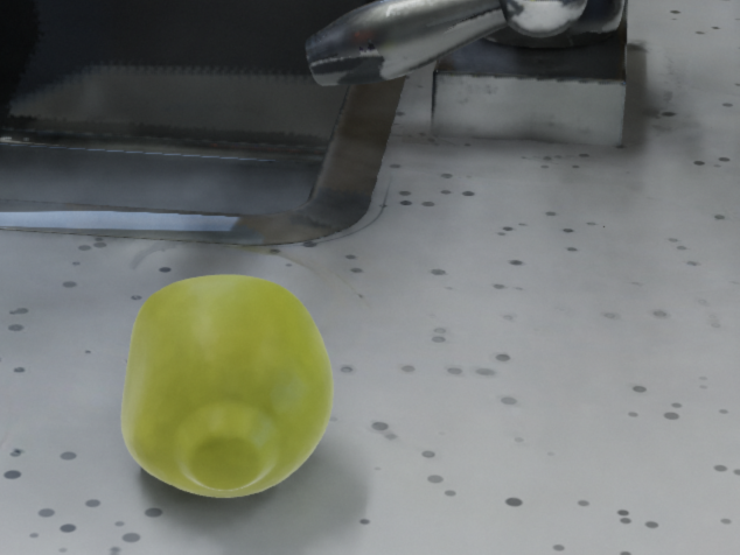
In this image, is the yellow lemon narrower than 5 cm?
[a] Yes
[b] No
[a]
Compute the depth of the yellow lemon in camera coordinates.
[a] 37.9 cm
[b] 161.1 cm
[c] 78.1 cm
[a]
